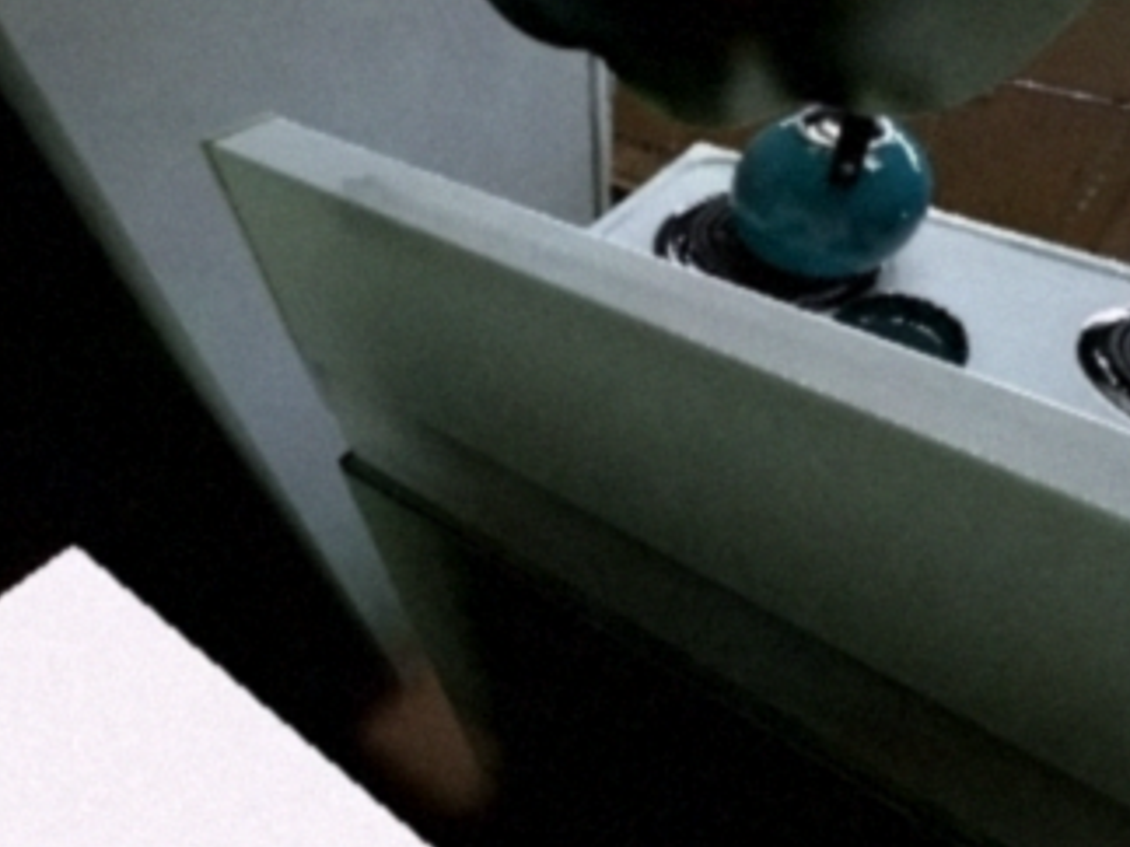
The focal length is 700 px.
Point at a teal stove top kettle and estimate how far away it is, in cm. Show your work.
Pixel: (869, 222)
Opposite edges: (731, 192), (930, 192)
Size in pixels = 930 − 731 = 199 px
Actual size ≈ 18.8 cm
Depth = focal length × actual size / size in pixels = 700 × 18.8 / 199 = 66.1 cm
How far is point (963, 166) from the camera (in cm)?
173.1
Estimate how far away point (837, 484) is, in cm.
29.5
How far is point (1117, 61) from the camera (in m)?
1.443
